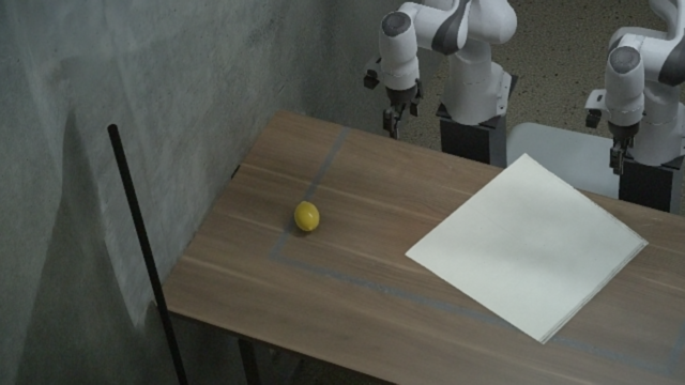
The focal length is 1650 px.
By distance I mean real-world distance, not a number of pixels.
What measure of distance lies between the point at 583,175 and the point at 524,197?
72.3 cm

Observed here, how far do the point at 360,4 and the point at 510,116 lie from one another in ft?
2.954

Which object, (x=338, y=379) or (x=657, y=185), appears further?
(x=338, y=379)

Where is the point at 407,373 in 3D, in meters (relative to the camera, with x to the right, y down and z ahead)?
(0.153, 0.430, 3.913)

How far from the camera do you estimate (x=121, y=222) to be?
153.41 inches

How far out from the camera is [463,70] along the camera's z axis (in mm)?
4305

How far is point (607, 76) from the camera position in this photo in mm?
3682

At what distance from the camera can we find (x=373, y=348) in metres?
3.972

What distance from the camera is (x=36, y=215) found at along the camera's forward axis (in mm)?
3431

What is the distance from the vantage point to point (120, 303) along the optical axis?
3999 millimetres

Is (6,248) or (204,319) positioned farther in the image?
(204,319)

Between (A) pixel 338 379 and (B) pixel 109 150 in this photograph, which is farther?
(A) pixel 338 379

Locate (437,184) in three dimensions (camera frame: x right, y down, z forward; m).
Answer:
(0.247, -0.021, 4.303)

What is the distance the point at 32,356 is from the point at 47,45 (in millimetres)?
683

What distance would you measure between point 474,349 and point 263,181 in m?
0.785

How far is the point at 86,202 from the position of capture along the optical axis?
3702mm

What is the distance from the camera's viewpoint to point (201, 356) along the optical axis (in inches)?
179.17
